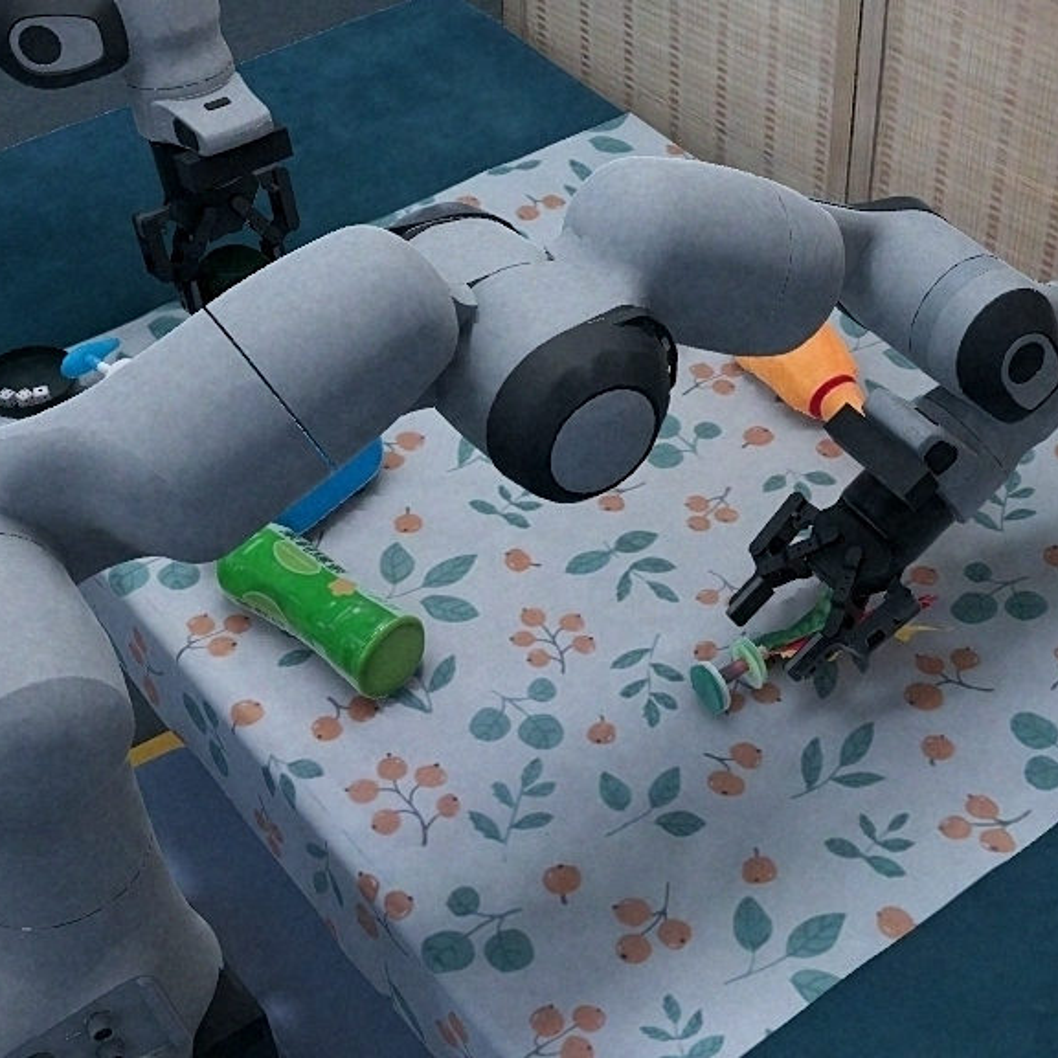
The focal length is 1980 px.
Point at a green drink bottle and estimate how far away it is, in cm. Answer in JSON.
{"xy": [318, 596], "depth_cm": 143.4}
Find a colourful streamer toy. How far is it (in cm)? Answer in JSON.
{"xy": [709, 682], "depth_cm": 141.2}
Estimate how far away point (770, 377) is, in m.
1.664
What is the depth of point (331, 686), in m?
1.451
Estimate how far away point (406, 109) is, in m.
2.026
